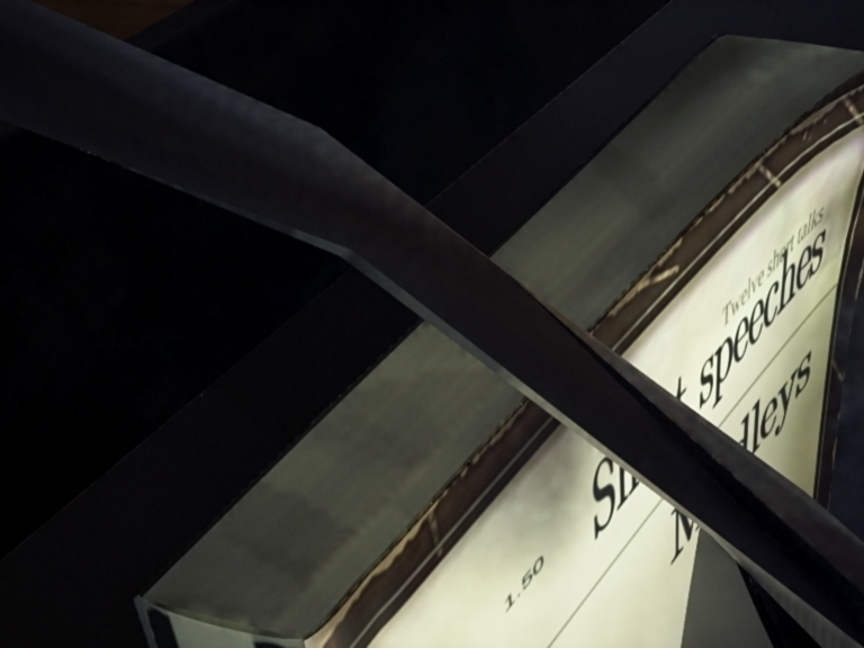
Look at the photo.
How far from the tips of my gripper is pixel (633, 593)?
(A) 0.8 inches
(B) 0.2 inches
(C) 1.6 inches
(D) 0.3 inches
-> (C) 1.6 inches
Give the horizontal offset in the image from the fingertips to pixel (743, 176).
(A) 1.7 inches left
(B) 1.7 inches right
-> (B) 1.7 inches right
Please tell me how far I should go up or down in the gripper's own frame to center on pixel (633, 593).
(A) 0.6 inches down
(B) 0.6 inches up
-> (A) 0.6 inches down
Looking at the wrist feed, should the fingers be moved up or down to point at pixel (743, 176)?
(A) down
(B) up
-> (B) up
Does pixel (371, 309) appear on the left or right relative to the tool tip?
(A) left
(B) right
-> (B) right
